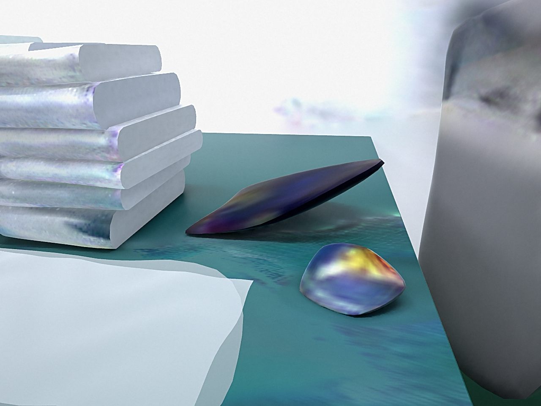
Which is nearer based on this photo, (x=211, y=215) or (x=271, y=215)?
(x=271, y=215)

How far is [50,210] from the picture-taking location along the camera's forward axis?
0.586 meters

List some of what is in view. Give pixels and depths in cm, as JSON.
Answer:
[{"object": "small shiny rounded lozenge", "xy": [345, 284], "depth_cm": 46.2}, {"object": "wrapped package", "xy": [15, 140], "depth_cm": 56.0}, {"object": "dark pouch", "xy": [285, 194], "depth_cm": 64.9}]

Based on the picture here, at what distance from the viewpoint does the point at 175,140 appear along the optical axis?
684mm

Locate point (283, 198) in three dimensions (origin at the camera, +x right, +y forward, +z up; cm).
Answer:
(2.0, 63.4, 0.8)

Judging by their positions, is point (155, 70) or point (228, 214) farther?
point (155, 70)

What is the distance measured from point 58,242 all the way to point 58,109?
200 millimetres

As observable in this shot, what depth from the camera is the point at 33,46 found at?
831mm

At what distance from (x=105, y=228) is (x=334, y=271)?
1.052 ft

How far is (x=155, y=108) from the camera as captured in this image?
0.673m

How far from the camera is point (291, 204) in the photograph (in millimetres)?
590

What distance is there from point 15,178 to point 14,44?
416 millimetres

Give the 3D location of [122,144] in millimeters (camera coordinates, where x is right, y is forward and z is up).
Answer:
(-197, 544, 77)

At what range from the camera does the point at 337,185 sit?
22.65 inches

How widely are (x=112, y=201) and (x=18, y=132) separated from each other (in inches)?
6.32

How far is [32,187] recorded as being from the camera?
57.4 centimetres

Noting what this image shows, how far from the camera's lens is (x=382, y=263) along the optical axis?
1.545 feet

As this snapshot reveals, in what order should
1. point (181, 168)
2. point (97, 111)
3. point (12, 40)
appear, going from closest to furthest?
point (97, 111)
point (181, 168)
point (12, 40)
